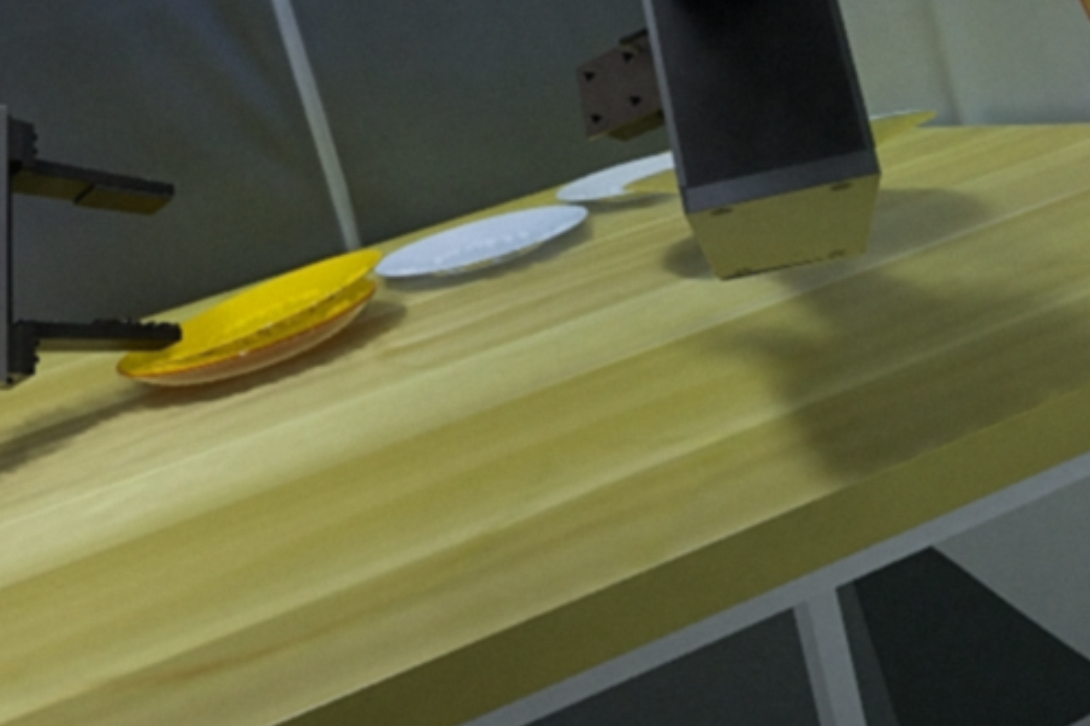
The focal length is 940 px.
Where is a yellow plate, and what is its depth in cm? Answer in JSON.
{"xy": [268, 312], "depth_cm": 54.6}
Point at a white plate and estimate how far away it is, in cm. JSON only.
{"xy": [417, 257], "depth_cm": 64.6}
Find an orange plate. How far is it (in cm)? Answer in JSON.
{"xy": [325, 330], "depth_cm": 48.4}
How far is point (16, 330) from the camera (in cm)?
44.7
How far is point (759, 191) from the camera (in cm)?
21.7
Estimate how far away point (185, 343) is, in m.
0.536
